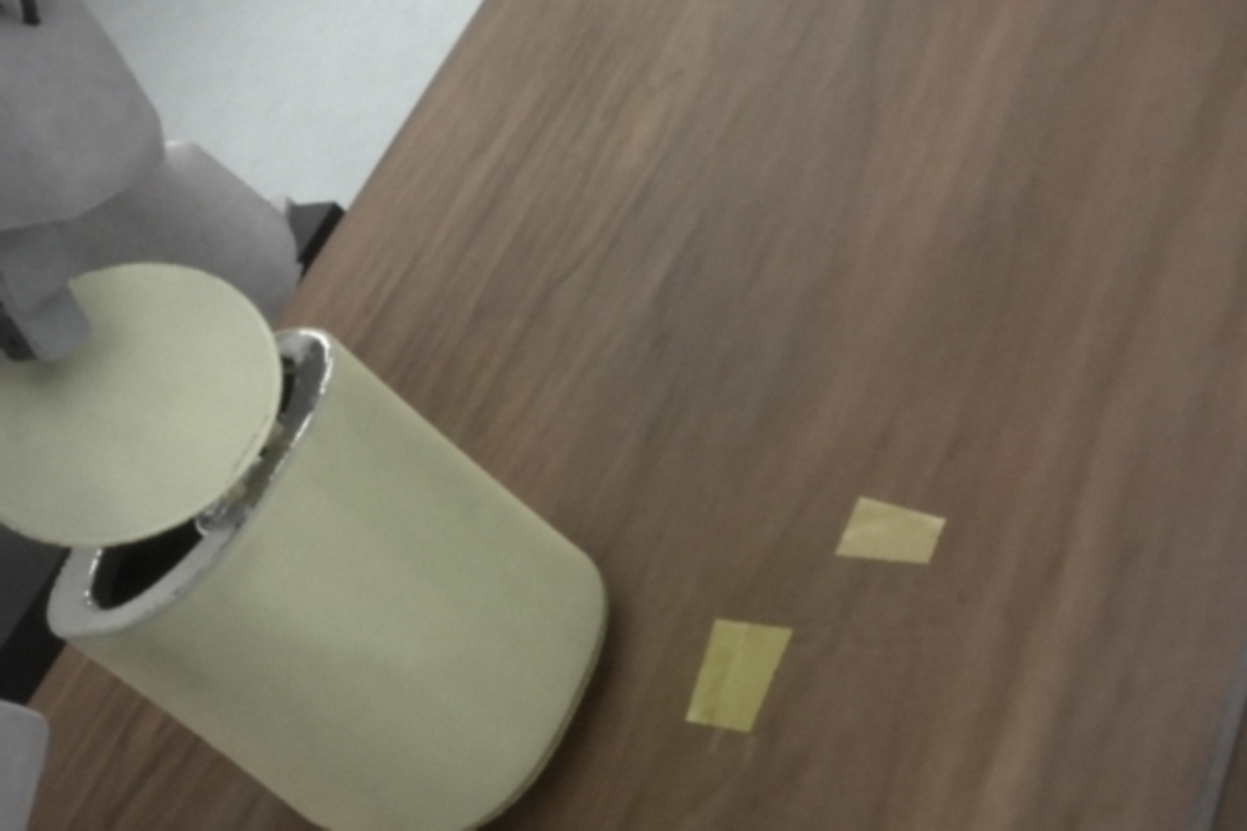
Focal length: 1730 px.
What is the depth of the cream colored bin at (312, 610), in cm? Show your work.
Physical span ≈ 13.1 cm
Opposite edges: (163, 707), (395, 394)
Span in the image = √((395 − 163)² + (707 − 394)²) = 390 px
Distance from the camera = focal length × physical span ÷ span in the image = 1730 × 13.1 ÷ 390 = 58.1 cm
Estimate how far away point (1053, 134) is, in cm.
69.3
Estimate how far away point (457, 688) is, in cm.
58.1
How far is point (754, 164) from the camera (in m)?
0.789
